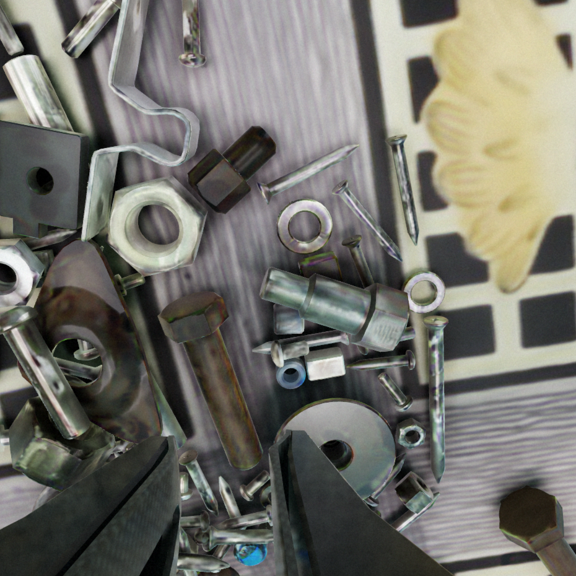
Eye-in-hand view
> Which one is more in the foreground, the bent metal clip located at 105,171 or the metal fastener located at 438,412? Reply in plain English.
Closer: the bent metal clip
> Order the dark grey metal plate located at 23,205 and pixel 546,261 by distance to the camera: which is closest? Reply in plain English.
Looks like the dark grey metal plate located at 23,205.
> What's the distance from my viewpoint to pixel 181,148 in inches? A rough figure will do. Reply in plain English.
Looks like 5 inches.
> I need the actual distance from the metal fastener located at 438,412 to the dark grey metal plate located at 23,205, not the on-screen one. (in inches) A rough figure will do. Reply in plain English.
approx 4 inches
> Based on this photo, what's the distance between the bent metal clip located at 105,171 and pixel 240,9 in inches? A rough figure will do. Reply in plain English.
About 2 inches, straight-line.
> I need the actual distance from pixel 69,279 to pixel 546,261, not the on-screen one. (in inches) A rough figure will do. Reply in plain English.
About 5 inches.
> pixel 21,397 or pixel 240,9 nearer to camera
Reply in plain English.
Pixel 240,9 is the nearer one.
